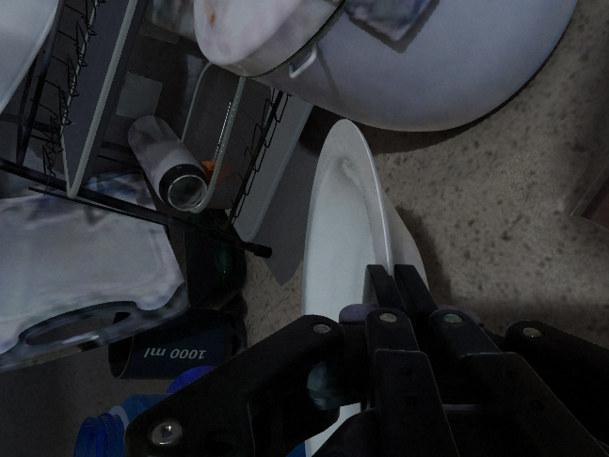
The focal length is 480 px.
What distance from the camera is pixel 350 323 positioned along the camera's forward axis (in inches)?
5.34

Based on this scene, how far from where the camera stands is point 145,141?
709mm

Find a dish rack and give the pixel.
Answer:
(116,25)

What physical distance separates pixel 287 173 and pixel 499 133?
1.110ft

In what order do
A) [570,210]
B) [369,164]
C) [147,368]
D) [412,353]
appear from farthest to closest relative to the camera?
[147,368] > [570,210] > [369,164] > [412,353]

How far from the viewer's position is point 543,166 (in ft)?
1.300

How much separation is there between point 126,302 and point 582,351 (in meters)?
0.497

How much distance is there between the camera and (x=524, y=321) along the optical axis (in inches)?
5.02

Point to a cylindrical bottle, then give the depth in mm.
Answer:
(160, 167), 640 mm

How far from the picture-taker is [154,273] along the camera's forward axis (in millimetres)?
576

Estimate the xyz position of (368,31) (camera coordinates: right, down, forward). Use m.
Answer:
(0.042, -0.129, 0.316)

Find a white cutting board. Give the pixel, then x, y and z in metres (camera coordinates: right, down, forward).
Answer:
(86, 247), at (-0.286, 0.025, 0.622)

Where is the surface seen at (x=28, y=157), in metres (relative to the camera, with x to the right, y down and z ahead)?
(-0.438, -0.113, 0.753)

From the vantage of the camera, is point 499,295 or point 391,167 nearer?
point 499,295

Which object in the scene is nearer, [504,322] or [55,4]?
[504,322]

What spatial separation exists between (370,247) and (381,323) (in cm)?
17.9

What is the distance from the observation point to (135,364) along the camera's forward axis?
0.613 m

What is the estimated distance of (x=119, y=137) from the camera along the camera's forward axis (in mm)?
801

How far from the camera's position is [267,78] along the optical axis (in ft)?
1.222

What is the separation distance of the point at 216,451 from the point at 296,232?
1.894 feet
